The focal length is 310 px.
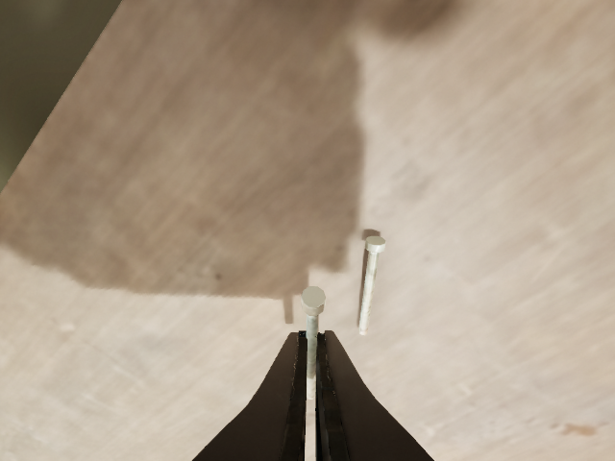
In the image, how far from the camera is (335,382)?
6.4cm

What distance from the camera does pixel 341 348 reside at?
8.1cm

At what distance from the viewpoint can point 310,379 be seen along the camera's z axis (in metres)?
0.097

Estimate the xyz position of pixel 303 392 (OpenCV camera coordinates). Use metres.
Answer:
(-0.001, 0.031, 0.061)

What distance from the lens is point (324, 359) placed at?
0.074m

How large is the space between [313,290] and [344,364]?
0.020 metres

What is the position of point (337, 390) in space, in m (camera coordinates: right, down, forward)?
(0.006, 0.031, 0.061)

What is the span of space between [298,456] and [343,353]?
0.112ft

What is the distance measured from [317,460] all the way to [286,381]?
0.085 ft

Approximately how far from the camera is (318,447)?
7.7cm

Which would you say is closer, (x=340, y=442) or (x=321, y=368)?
(x=340, y=442)

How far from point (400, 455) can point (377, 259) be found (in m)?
0.064

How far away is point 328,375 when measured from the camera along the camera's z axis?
6.6 cm

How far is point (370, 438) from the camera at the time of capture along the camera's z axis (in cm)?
4.8

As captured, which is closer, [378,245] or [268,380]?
[268,380]

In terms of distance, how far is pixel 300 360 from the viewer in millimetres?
75

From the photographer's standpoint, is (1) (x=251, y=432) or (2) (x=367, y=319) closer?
(1) (x=251, y=432)
